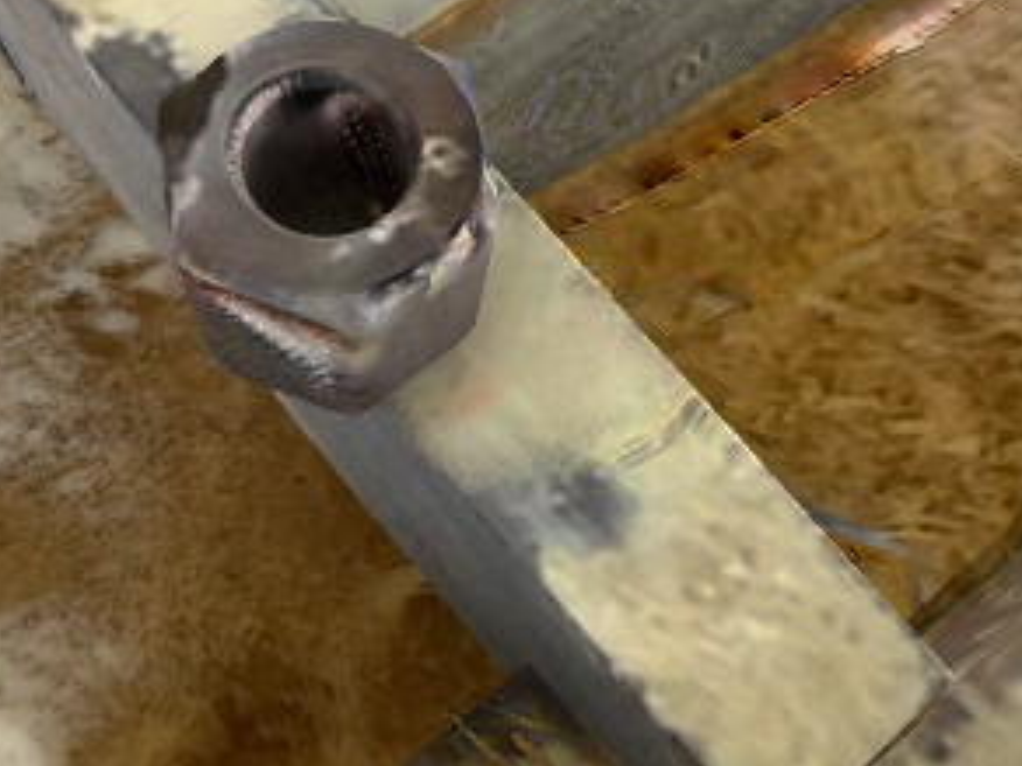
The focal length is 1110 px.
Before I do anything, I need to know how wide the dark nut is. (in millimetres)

approximately 41 millimeters

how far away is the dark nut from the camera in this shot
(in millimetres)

approximately 136 millimeters

